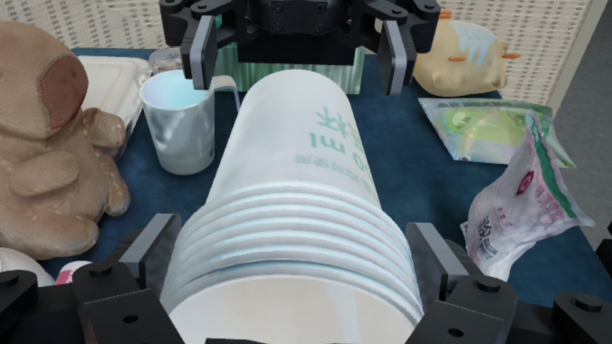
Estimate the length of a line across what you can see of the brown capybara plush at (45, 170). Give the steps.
Actual span ≈ 19.8 cm
Endpoints: (13, 21), (64, 257)
Span in pixels = √((64 - 13)² + (257 - 21)²) = 241 px
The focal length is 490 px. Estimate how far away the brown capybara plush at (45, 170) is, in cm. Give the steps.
Distance from the camera = focal length · actual span / span in pixels = 490 · 19.8 / 241 = 40.3 cm
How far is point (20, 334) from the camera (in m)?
0.101
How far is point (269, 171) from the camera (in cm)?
14.1
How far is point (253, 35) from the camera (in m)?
0.284
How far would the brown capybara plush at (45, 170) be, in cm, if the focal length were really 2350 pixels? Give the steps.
Distance from the camera = focal length · actual span / span in pixels = 2350 · 19.8 / 241 = 193.1 cm
